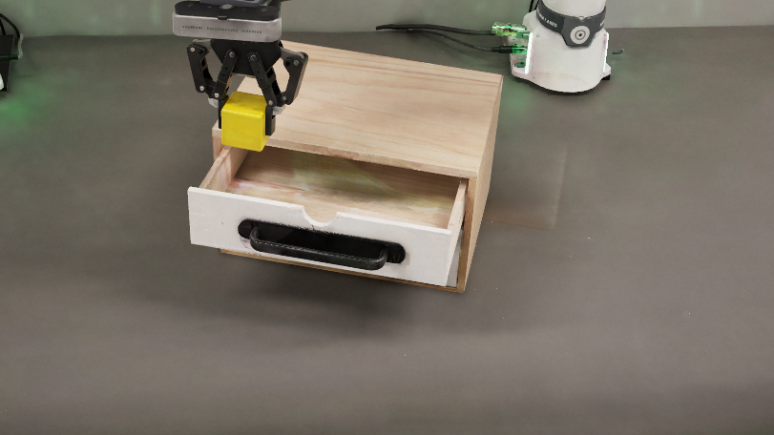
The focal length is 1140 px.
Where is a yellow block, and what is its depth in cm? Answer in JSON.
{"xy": [243, 110], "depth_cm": 134.0}
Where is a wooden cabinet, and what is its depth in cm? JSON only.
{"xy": [367, 185], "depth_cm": 153.9}
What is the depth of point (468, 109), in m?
1.567
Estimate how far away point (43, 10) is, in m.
1.986
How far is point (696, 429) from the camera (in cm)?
140.7
